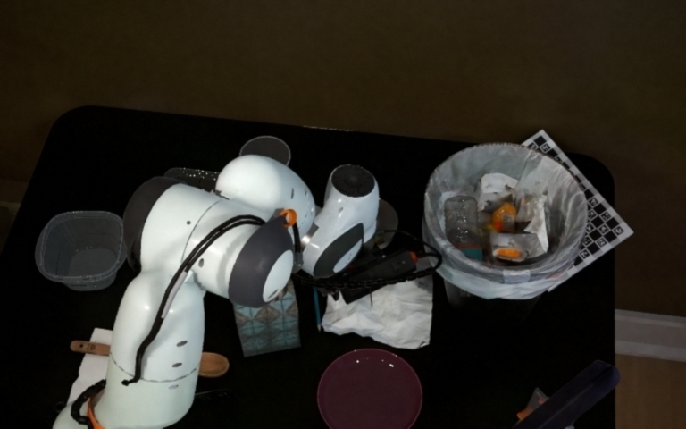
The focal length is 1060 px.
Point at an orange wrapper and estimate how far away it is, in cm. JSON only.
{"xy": [498, 221], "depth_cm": 186.4}
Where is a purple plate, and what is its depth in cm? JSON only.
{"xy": [380, 403], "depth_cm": 189.3}
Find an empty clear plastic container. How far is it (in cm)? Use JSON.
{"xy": [96, 252], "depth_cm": 209.9}
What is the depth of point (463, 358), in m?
1.948
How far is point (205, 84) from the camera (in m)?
2.227
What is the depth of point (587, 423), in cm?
186.9
